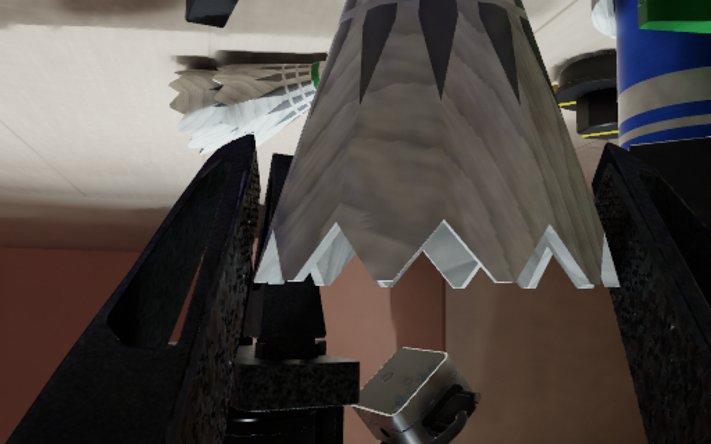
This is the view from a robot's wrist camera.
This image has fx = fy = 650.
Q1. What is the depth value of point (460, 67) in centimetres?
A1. 10.1

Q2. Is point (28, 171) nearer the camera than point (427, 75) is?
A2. No

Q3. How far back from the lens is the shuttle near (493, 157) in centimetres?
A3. 9.5

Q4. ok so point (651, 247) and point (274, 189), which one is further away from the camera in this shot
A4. point (274, 189)

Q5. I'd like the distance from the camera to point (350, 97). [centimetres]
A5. 10.4

